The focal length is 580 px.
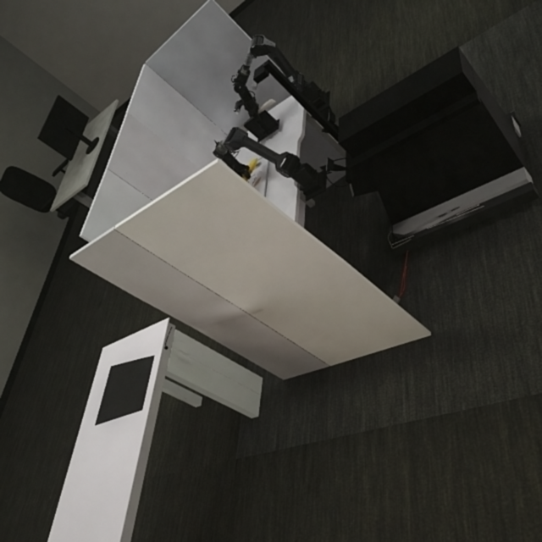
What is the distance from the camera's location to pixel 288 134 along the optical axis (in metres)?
3.122

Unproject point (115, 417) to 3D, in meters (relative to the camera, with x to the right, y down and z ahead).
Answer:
(-0.776, 0.733, 2.902)

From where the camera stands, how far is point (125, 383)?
118.19 inches

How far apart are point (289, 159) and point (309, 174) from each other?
0.112 meters

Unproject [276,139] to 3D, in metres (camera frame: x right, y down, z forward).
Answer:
(0.030, -0.721, 3.184)

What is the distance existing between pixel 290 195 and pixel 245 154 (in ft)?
2.174

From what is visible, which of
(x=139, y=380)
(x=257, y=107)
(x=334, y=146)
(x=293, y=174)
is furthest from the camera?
(x=334, y=146)

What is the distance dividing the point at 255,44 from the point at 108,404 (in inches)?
76.61

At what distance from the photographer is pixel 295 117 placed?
10.378ft

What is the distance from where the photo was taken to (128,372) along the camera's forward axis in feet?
9.974

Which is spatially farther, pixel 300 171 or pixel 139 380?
pixel 139 380

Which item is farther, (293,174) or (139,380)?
(139,380)

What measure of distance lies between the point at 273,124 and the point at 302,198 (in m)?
0.799

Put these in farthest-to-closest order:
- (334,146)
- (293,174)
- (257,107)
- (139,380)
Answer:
(334,146) → (257,107) → (139,380) → (293,174)

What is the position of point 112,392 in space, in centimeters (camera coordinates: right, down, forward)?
(-83.3, 63.7, 304.9)

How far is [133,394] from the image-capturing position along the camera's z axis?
2898mm

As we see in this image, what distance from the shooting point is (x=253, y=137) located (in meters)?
3.383

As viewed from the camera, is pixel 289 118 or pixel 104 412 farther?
pixel 289 118

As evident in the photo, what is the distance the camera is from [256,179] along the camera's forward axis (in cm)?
309.1

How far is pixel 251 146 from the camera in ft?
8.491

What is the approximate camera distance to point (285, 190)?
2861mm

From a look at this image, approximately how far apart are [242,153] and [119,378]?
4.698 feet

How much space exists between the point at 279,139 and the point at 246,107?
0.239 metres
